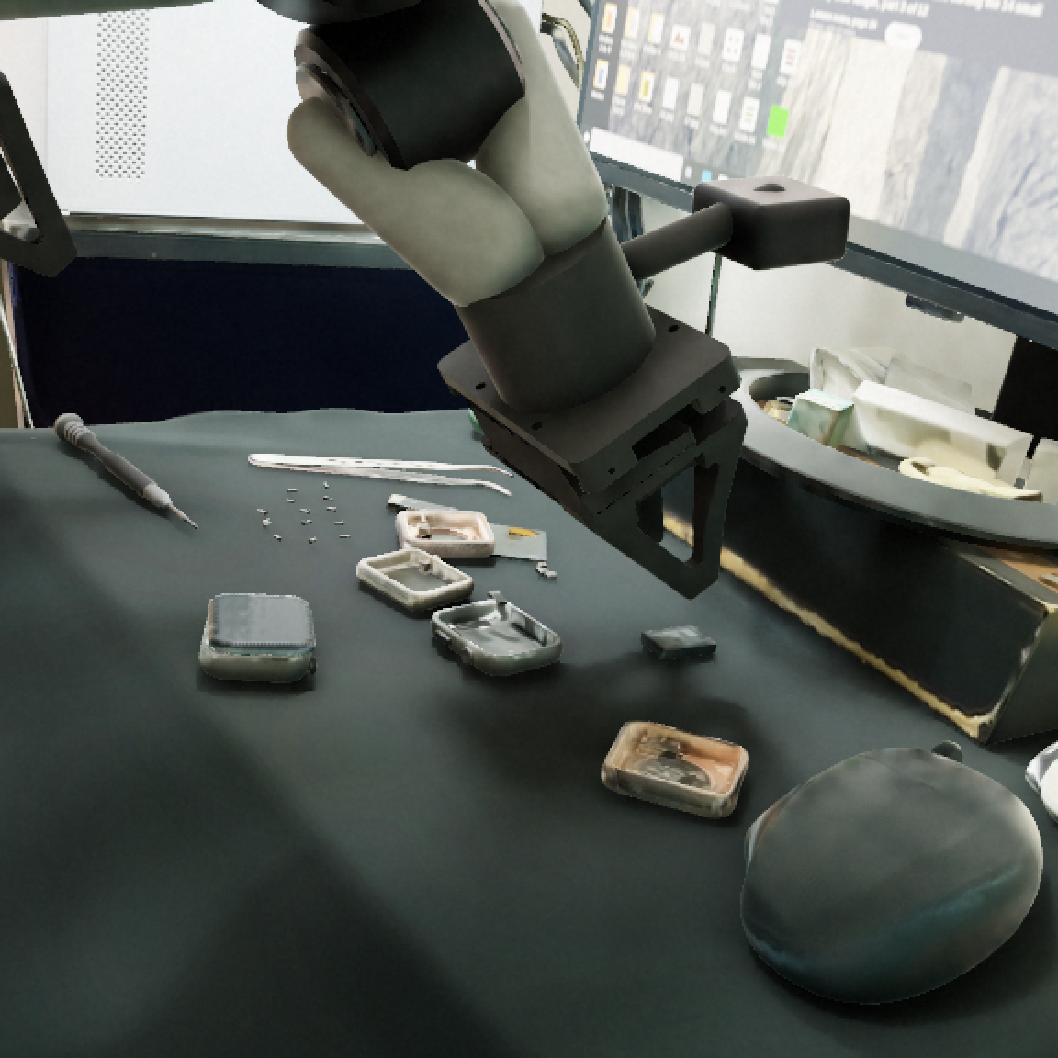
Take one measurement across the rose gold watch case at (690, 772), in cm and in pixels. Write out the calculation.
Physical size ≈ 4.4 cm
Edge pixels: (609, 750), (741, 786)
Apparent size = √((741 − 609)² + (786 − 750)²) = 137 px
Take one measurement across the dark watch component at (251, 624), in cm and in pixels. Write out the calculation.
Physical size ≈ 3.5 cm
Edge pixels: (208, 624), (314, 624)
Apparent size = 314 − 208 = 106 px
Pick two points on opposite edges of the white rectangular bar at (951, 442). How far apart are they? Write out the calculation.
Physical size ≈ 7.8 cm
Edge pixels: (852, 411), (1020, 464)
Apparent size = √((1020 − 852)² + (464 − 411)²) = 176 px
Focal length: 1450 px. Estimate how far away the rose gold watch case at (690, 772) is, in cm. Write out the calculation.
Depth = focal length × physical size / apparent size = 1450 × 4.4 / 137 = 46.6 cm
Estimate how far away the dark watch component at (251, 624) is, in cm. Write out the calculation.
Depth = focal length × physical size / apparent size = 1450 × 3.5 / 106 = 47.9 cm
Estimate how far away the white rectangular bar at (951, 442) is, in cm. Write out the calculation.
Depth = focal length × physical size / apparent size = 1450 × 7.8 / 176 = 64.3 cm
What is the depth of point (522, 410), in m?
0.475
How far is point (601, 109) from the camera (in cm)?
78.4
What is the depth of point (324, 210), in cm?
77.5
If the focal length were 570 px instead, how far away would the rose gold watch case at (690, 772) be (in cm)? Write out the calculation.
Depth = focal length × physical size / apparent size = 570 × 4.4 / 137 = 18.3 cm
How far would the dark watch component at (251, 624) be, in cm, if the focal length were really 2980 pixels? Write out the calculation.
Depth = focal length × physical size / apparent size = 2980 × 3.5 / 106 = 98.4 cm
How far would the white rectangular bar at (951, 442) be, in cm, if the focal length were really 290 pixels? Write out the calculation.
Depth = focal length × physical size / apparent size = 290 × 7.8 / 176 = 12.9 cm
